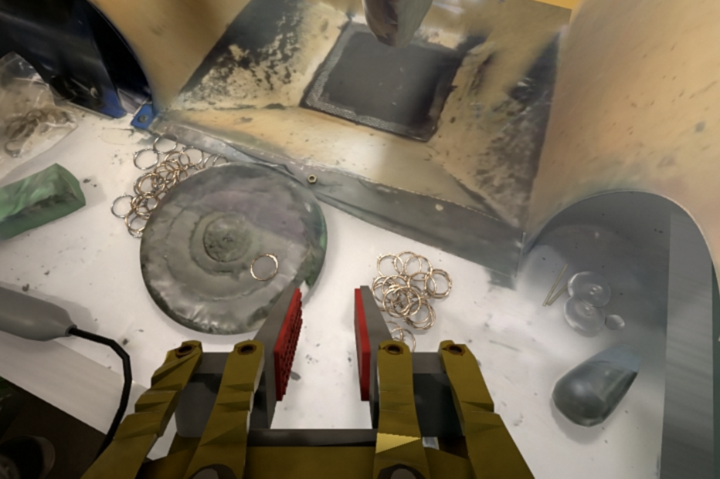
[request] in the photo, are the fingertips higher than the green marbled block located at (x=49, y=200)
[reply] No
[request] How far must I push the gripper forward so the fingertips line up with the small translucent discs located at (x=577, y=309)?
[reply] Roughly 37 millimeters
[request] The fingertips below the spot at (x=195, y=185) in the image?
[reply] Yes
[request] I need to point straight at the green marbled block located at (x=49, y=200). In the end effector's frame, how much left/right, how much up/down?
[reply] 203 millimeters to the left and 50 millimeters up
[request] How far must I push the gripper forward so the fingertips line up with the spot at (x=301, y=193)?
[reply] Roughly 73 millimeters
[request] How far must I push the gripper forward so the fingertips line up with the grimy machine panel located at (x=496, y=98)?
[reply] Roughly 170 millimeters
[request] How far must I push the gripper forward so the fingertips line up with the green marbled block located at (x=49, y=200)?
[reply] Roughly 68 millimeters
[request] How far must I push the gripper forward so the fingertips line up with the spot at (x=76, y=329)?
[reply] Roughly 27 millimeters
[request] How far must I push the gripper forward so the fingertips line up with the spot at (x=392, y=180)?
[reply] Roughly 102 millimeters
